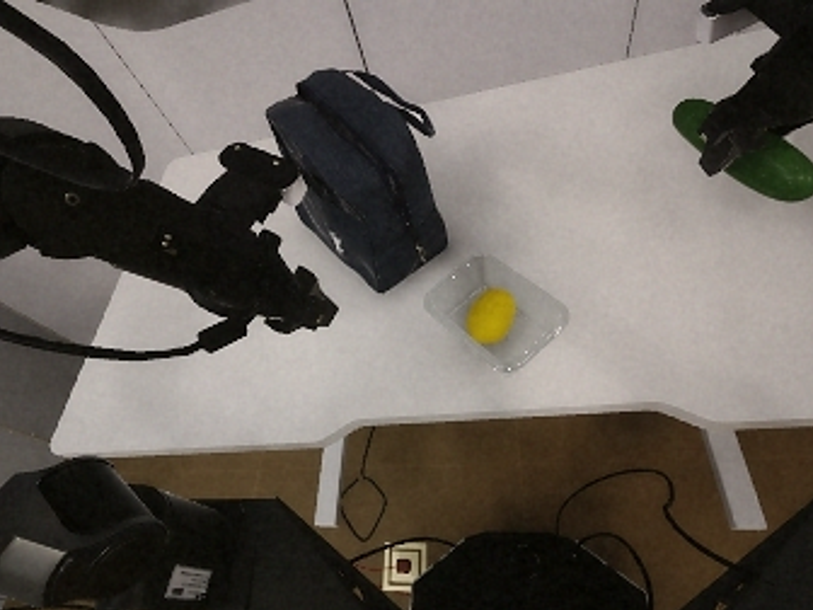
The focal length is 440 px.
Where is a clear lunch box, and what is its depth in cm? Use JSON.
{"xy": [523, 342], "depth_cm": 49.5}
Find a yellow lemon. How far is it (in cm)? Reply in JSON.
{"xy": [497, 301], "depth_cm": 47.6}
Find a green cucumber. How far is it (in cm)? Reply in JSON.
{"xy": [760, 170], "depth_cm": 40.8}
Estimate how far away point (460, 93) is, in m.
0.75
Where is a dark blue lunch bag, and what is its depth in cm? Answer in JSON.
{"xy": [383, 199], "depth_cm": 47.0}
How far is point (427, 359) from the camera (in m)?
0.52
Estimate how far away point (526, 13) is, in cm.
64.3
